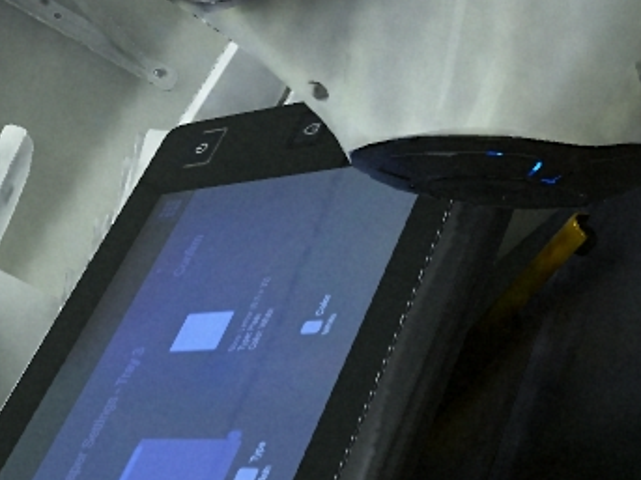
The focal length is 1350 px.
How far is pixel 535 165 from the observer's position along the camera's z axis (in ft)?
0.970

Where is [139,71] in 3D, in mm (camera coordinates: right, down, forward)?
(-191, -177, 1424)

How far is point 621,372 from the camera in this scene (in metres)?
0.569

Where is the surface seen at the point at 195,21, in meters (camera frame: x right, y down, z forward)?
(-0.138, -0.240, 1.489)

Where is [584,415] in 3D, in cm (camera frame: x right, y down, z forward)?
(11.0, 7.4, 57.4)

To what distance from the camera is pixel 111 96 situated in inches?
55.11

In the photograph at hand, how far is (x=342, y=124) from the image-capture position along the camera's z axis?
1.047 feet

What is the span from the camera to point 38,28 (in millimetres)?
1405

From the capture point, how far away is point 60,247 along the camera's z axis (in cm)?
129.3

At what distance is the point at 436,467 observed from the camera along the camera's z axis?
684mm

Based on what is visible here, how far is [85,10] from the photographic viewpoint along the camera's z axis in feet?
4.555

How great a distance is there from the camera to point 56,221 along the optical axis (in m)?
1.305
